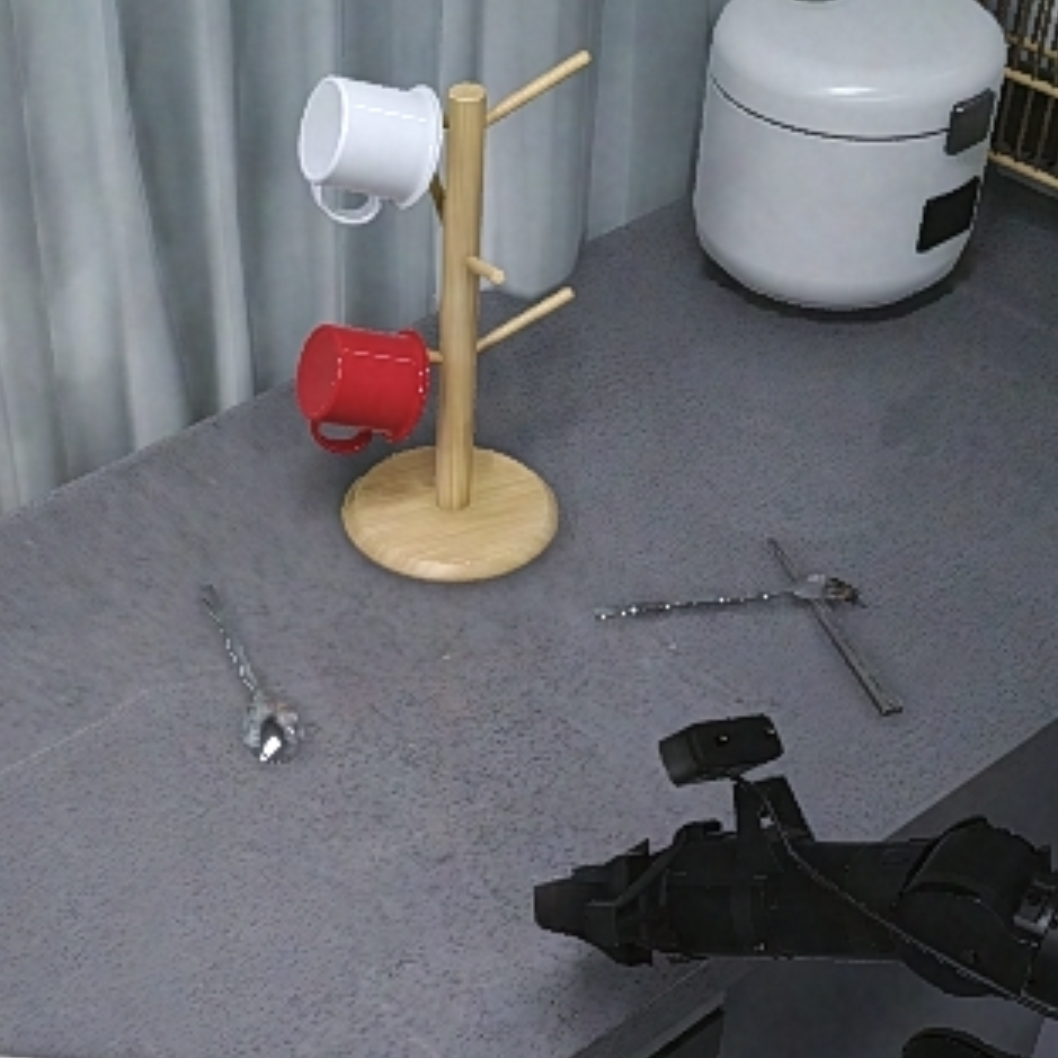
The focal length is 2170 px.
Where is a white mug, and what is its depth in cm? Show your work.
Pixel: (387, 163)
Edge pixels: (298, 146), (438, 158)
Size in pixels = √((438 - 298)² + (158 - 146)²) = 141 px
True size ≈ 9.0 cm
Depth = focal length · true size / size in pixels = 2170 · 9.0 / 141 = 138.5 cm
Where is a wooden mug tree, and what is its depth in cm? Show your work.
Pixel: (407, 508)
Edge pixels: (445, 581), (480, 88)
Size in pixels = √((480 - 445)² + (581 - 88)²) = 494 px
True size ≈ 33.5 cm
Depth = focal length · true size / size in pixels = 2170 · 33.5 / 494 = 147.2 cm
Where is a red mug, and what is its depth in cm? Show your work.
Pixel: (390, 383)
Edge pixels: (298, 388), (428, 388)
Size in pixels = 428 - 298 = 130 px
True size ≈ 8.8 cm
Depth = focal length · true size / size in pixels = 2170 · 8.8 / 130 = 146.9 cm
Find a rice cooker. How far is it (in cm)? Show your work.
Pixel: (812, 218)
Edge pixels: (703, 119), (986, 155)
Size in pixels = √((986 - 703)² + (155 - 119)²) = 285 px
True size ≈ 21.4 cm
Depth = focal length · true size / size in pixels = 2170 · 21.4 / 285 = 162.9 cm
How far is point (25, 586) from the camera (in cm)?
149.8
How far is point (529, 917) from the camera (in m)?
1.262
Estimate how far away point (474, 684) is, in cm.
141.2
